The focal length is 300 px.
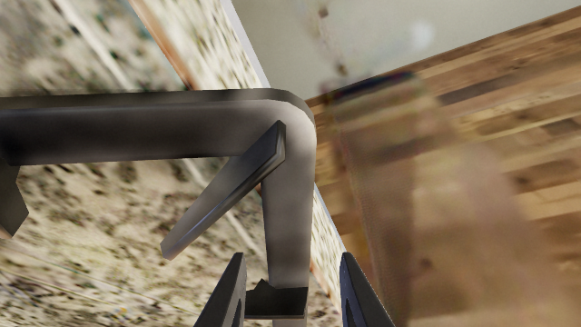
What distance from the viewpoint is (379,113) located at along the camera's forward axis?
2.641 feet

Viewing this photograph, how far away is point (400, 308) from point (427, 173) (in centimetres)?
27.3

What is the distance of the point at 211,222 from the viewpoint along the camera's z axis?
8.4 centimetres

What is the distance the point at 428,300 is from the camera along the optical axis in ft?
1.442

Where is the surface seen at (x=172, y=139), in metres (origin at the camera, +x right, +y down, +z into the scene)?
(-0.034, -0.007, 0.085)

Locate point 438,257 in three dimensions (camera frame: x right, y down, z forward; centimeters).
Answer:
(23.8, 15.1, 47.6)

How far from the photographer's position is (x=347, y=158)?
0.721 m

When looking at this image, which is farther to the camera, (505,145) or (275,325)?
(505,145)

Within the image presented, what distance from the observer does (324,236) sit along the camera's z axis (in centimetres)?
19.9

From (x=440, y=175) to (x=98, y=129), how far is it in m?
0.613

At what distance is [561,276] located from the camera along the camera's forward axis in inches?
15.69

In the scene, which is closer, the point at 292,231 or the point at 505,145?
the point at 292,231

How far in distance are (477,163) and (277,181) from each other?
0.601m

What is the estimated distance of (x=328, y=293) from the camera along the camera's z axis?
16.5cm

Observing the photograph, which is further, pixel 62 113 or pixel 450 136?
pixel 450 136

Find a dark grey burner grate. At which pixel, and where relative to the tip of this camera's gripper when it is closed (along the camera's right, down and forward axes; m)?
[170, 123], offset (-0.034, -0.048, -0.031)

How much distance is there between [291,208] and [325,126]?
2.511 ft

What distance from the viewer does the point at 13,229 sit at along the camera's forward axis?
0.087 m
